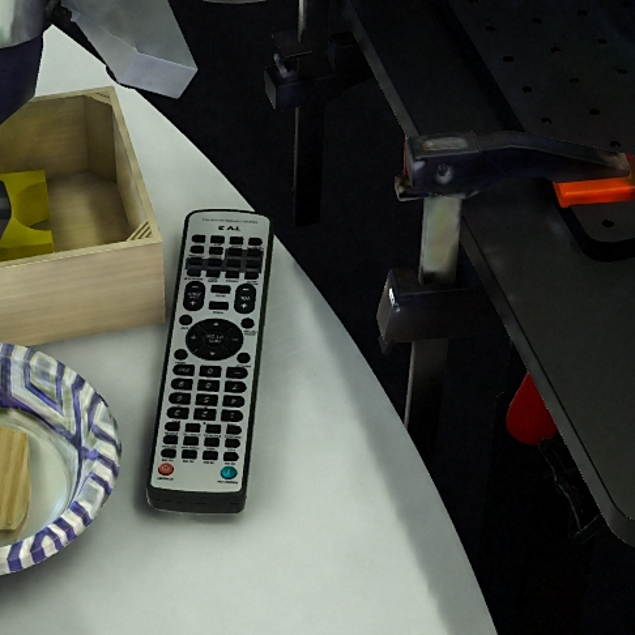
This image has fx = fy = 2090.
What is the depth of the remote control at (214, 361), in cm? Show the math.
Real size ≈ 5.0 cm
Edges: (164, 356), (259, 366)
Size in the image = √((259 - 164)² + (366 - 356)²) = 96 px
Distance = focal length · real size / size in the image = 2090 · 5.0 / 96 = 108.9 cm
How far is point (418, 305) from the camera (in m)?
1.016
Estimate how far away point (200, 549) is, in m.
1.031
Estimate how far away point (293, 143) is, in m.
2.375
